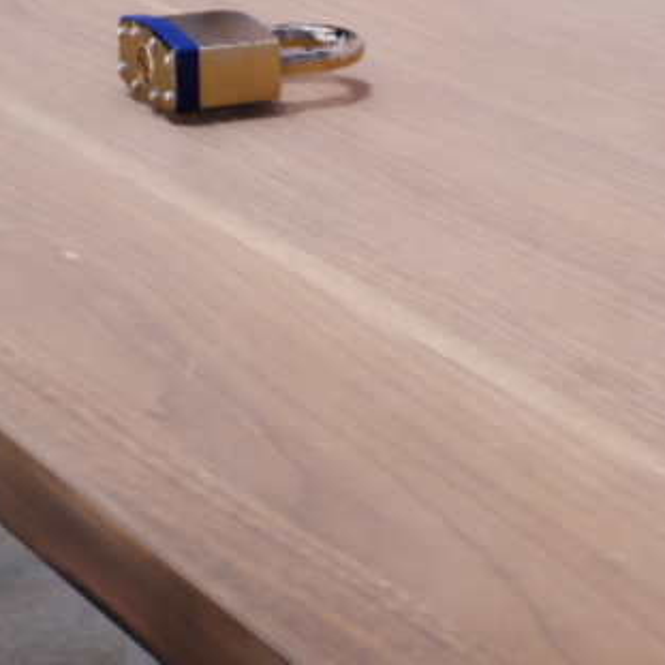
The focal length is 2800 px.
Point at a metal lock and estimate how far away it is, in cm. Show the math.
Position in the image: (210, 63)
Edge pixels: (117, 67), (363, 54)
Size in pixels = sqrt((363 - 117)**2 + (67 - 54)**2) = 246 px
Physical size ~ 8.0 cm
Distance from the camera = focal length * physical size / size in pixels = 2800 * 8.0 / 246 = 91.1 cm
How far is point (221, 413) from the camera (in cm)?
63.0
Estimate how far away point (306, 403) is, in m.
0.64
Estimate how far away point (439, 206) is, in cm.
78.6
